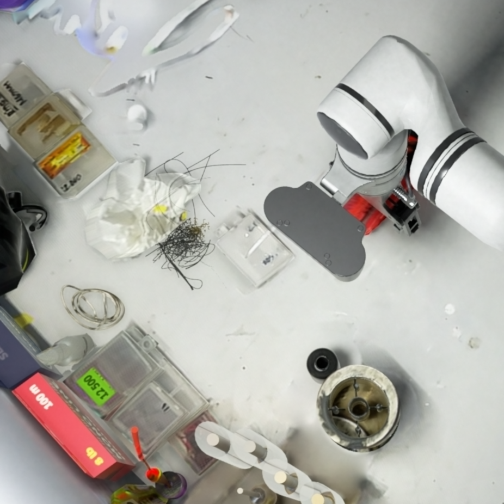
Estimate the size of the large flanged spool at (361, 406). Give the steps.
Physical size: about 7.4 cm
Edge pixels: (328, 435), (390, 381)
Size in pixels = sqrt((390 - 328)^2 + (435 - 381)^2) = 82 px
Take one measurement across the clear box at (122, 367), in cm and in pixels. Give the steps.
Physical size: about 8.6 cm
Edge pixels: (83, 402), (154, 339)
Size in pixels = sqrt((154 - 83)^2 + (402 - 339)^2) = 95 px
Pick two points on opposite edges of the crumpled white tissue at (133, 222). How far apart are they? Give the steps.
Physical size: about 9.1 cm
Edge pixels: (115, 257), (159, 174)
Size in pixels = sqrt((159 - 115)^2 + (257 - 174)^2) = 94 px
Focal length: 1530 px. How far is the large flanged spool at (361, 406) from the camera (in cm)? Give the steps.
Distance = focal length * physical size / size in pixels = 1530 * 7.4 / 82 = 138.1 cm
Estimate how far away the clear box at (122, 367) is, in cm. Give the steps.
Distance = focal length * physical size / size in pixels = 1530 * 8.6 / 95 = 138.5 cm
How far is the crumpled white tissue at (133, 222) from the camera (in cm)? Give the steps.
Distance = focal length * physical size / size in pixels = 1530 * 9.1 / 94 = 148.1 cm
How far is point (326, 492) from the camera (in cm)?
136.8
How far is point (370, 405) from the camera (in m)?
1.438
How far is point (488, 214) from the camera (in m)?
1.061
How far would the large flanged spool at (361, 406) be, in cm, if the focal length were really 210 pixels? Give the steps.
Distance = focal length * physical size / size in pixels = 210 * 7.4 / 82 = 19.0 cm
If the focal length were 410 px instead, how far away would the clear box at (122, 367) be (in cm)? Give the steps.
Distance = focal length * physical size / size in pixels = 410 * 8.6 / 95 = 37.1 cm
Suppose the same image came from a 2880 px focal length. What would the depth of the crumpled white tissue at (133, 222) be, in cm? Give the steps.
Distance = focal length * physical size / size in pixels = 2880 * 9.1 / 94 = 278.8 cm
